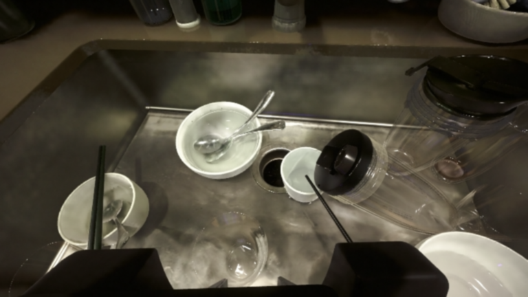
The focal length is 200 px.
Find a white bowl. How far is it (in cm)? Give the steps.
Position in the image: (226, 150)
Edges: (176, 140), (261, 140)
Apparent span = 261 - 176 = 85 px
Actual span ≈ 16.3 cm
Depth = focal length * actual span / apparent span = 200 * 16.3 / 85 = 38.4 cm
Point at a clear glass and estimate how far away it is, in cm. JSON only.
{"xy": [236, 240], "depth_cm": 31.9}
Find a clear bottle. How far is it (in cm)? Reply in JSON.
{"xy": [399, 182], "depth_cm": 24.3}
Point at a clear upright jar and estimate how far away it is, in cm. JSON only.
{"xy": [427, 125], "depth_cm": 24.4}
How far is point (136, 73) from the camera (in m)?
0.428
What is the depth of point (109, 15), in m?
0.397
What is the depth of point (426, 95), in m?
0.238
